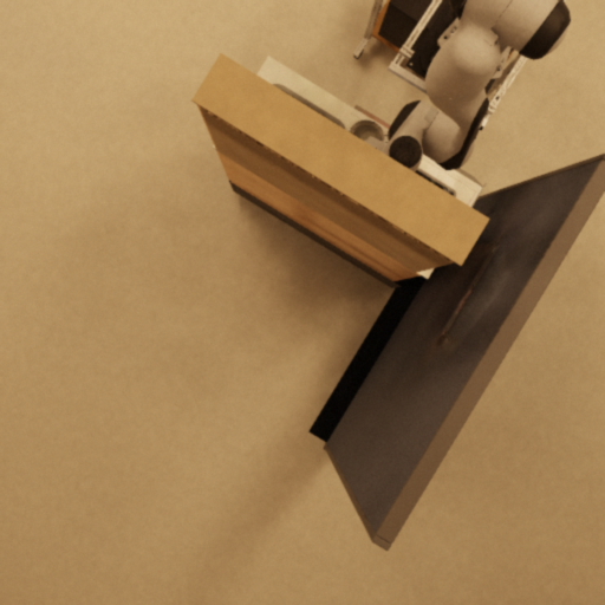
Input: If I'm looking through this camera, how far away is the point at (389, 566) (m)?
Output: 2.59
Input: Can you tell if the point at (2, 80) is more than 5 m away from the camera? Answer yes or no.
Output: no
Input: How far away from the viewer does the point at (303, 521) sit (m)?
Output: 2.58
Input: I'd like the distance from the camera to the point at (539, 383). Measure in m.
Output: 2.60
